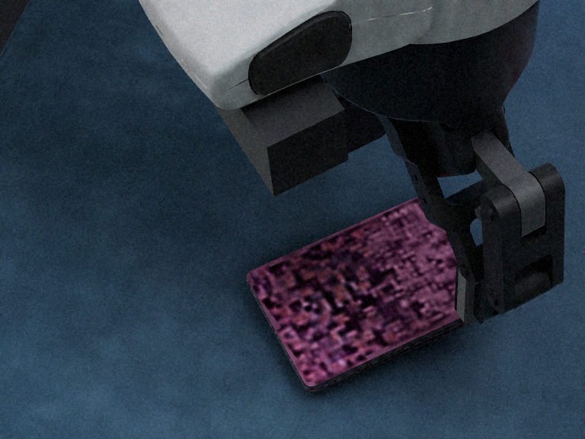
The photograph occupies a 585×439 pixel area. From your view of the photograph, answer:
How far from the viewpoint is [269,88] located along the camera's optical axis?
42.0cm

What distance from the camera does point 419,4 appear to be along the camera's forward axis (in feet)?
1.353

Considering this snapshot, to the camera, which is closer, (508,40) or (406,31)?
(406,31)

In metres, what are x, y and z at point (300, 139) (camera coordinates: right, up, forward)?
(0.002, 0.023, 0.423)

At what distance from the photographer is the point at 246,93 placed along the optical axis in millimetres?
418

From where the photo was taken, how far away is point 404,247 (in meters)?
0.623

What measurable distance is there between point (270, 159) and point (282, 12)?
0.043 metres

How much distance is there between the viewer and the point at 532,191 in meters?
0.473

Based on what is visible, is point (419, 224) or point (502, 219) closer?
point (502, 219)

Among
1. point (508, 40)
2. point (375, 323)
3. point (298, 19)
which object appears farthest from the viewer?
point (375, 323)

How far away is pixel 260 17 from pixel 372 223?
0.234 meters

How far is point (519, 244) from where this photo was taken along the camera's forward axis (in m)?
0.486

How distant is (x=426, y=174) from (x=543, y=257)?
4.9cm

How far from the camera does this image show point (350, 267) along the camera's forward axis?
2.032 feet

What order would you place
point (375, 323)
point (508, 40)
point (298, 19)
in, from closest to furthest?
point (298, 19) < point (508, 40) < point (375, 323)

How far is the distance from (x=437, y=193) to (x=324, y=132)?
9.5cm

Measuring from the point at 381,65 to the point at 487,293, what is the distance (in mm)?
104

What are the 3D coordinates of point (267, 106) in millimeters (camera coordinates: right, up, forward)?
(-7, 32, 426)

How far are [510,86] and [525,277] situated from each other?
0.071 m

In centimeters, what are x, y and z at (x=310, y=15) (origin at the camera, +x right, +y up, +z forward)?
(0.5, 5.5, 40.4)

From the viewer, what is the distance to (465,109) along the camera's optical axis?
0.472 m

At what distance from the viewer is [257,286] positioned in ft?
2.023

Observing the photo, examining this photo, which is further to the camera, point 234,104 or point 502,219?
point 502,219
